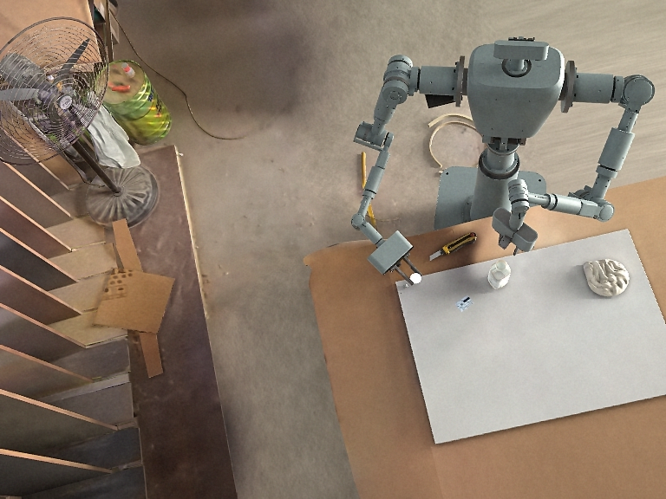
Of the two, the brown cardboard scrap at (x=142, y=294) and the crumpled rag at (x=610, y=283), the one nearest the camera is the crumpled rag.
The estimated distance from the pale draped cloth at (x=119, y=156) to the white board at (x=529, y=324) is 2.36 metres.
The crumpled rag at (x=610, y=283) and the brown cardboard scrap at (x=142, y=294) sit about 2.32 metres from each other.
The camera sees the pale draped cloth at (x=119, y=156) at a depth of 3.74 metres.
Seen from the camera, point (x=158, y=421) lies at a depth of 3.41 metres.
